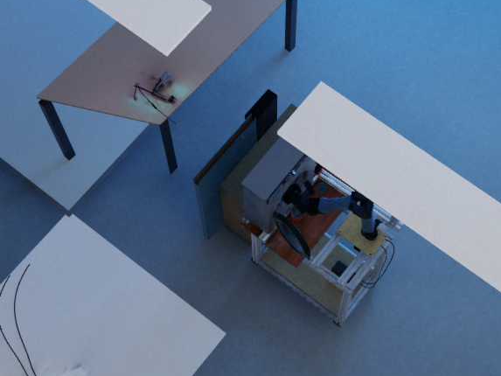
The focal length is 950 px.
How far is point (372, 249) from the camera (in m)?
4.68
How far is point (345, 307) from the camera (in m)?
4.90
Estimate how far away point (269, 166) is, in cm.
437.5
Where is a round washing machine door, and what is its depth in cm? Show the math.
Location: (290, 233)
Opposite edges: (275, 213), (309, 259)
Span in pixels = √((309 - 275)² + (259 - 213)²) = 57 px
Actual span ≈ 27.3 cm
Depth = focal length × actual span / span in pixels = 950 × 27.3 / 57 = 455.0 cm
